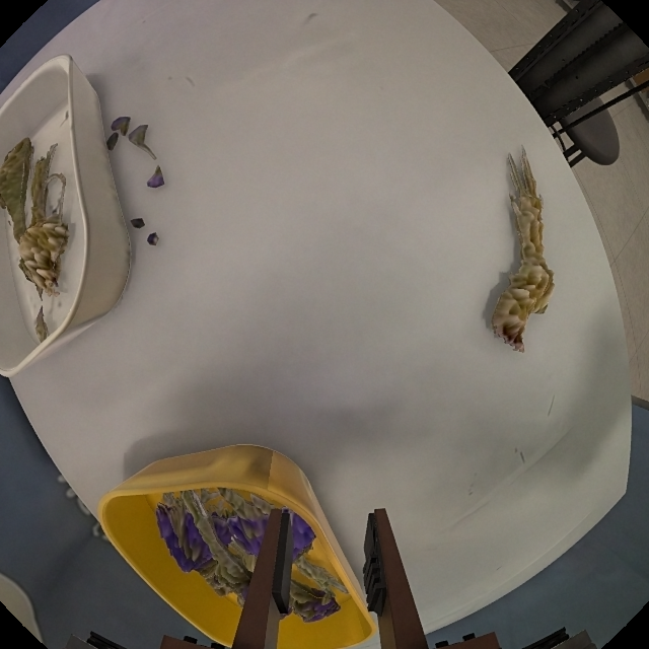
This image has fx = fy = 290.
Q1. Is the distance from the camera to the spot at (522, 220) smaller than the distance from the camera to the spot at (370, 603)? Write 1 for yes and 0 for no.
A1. 0

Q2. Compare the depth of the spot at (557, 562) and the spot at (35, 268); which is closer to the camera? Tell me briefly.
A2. Closer: the spot at (35, 268)

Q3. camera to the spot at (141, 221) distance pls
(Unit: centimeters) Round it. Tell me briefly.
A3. Somewhere near 16 centimeters.

